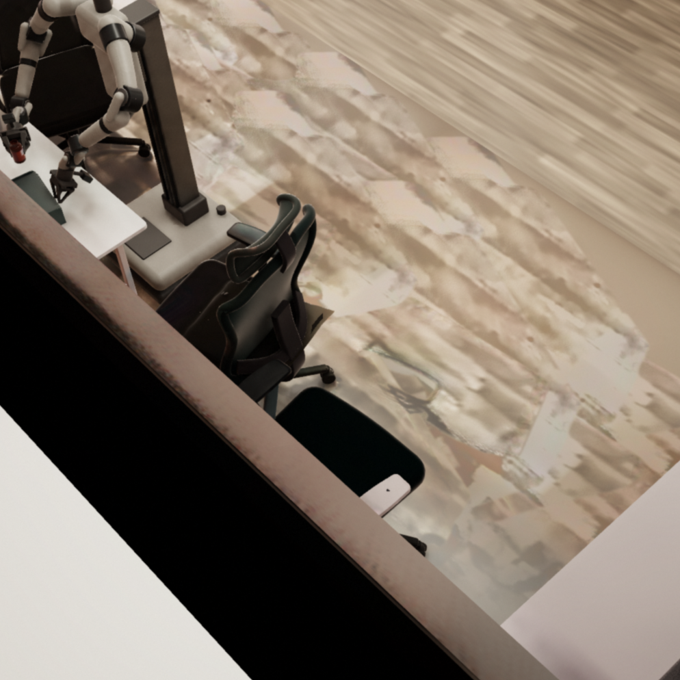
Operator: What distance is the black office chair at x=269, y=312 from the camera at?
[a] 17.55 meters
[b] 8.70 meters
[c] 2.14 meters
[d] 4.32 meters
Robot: d
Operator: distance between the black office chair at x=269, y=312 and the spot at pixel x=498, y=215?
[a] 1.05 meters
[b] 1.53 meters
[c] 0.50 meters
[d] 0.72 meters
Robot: b
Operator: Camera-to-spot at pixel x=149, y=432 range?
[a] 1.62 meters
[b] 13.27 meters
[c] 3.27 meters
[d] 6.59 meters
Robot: c
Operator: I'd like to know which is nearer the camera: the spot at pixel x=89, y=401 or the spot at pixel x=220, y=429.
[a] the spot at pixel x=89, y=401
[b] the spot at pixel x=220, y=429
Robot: b
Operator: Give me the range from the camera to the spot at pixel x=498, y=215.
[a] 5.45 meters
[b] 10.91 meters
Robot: a
